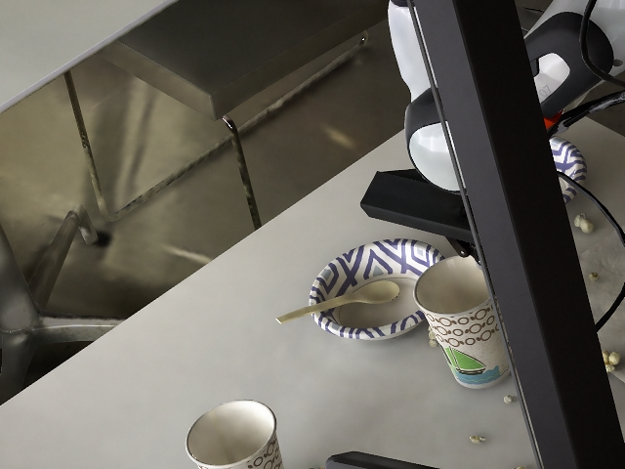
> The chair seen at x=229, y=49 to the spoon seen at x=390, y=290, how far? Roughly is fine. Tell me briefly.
Approximately 1.0 metres.
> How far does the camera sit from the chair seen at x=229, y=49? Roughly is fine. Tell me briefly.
Close to 3.6 metres.
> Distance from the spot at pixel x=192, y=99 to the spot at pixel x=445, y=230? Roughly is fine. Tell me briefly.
Looks like 1.4 metres.
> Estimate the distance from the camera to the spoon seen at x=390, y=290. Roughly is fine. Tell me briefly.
Estimated at 2.6 metres.
